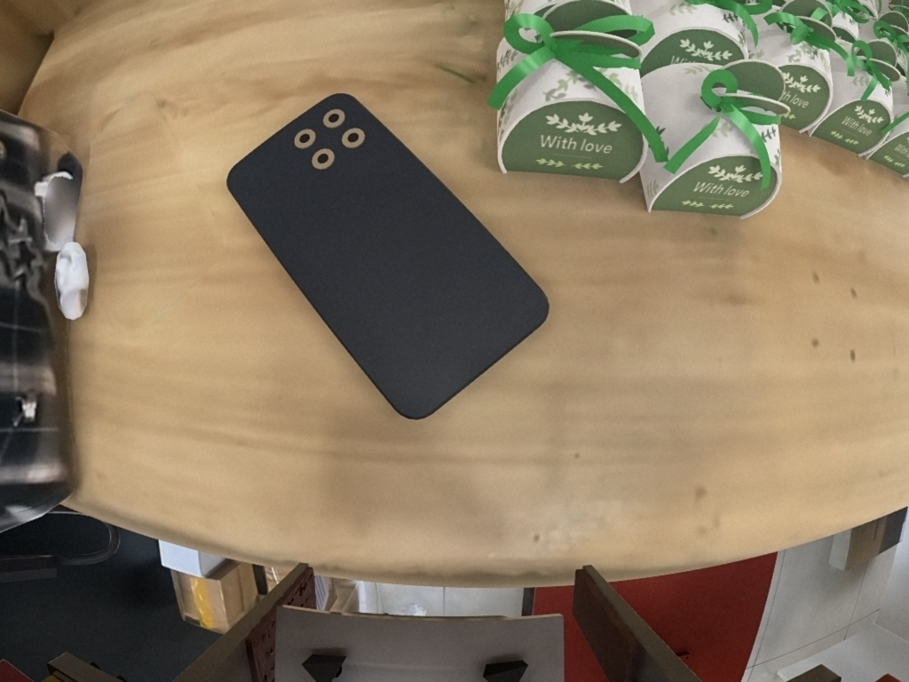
The in-plane displacement between the gripper axis and the black phone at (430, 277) amounts to 7 millimeters left and 127 millimeters up.
Your fingertips get to the surface at (24, 337) if you move the hand 264 millimeters left, 97 millimeters up and 24 millimeters forward.
The sideways and vertical offset from the gripper's axis to the surface at (11, 442) is 258 millimeters left and 33 millimeters up.
The gap from the gripper tips to the surface at (612, 155) is around 205 millimeters.
The remaining forward travel before the fingers are even with the black phone is 48 millimeters.
